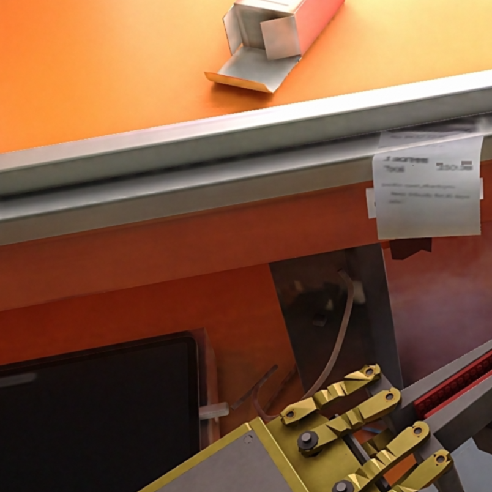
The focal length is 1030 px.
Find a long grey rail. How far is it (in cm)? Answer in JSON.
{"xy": [190, 136], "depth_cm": 54.3}
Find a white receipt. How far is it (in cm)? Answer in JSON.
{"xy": [423, 186], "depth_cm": 53.7}
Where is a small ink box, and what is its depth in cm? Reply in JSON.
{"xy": [264, 16], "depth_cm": 59.7}
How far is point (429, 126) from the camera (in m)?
0.556
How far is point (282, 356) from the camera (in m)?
0.850
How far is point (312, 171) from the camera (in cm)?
54.6
